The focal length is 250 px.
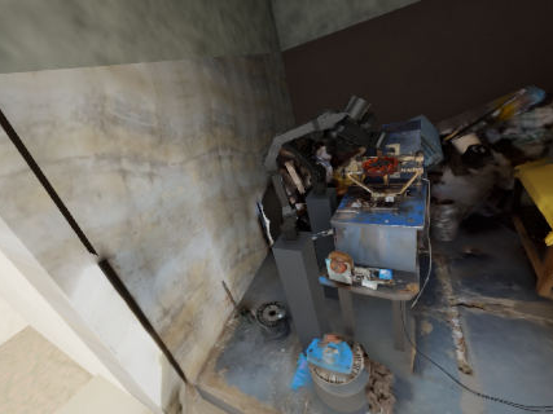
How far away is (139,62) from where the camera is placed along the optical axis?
117.1 centimetres

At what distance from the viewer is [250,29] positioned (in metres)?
2.229

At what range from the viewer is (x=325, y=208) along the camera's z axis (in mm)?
1445

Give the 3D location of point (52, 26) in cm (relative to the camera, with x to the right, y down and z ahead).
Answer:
(-82.0, -66.1, 84.4)

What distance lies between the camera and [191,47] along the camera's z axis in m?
1.512

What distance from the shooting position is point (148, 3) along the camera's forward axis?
4.038 ft

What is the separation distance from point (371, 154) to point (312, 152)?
1.042 meters

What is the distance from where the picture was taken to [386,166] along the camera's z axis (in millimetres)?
974

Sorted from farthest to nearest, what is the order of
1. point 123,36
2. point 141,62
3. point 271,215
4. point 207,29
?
point 271,215
point 207,29
point 141,62
point 123,36

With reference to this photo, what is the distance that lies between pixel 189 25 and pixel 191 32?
4.4cm

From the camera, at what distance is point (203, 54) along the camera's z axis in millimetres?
1624

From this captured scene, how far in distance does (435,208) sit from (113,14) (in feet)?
7.723

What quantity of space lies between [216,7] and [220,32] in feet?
0.559

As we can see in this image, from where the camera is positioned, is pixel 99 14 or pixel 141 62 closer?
pixel 99 14

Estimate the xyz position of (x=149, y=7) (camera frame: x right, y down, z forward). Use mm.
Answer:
(-656, -1036, 1237)

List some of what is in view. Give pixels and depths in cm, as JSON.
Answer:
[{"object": "dark grey spool", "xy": [276, 330], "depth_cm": 159.0}]

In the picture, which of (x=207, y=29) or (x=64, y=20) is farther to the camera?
(x=207, y=29)

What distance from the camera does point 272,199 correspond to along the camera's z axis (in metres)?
2.201
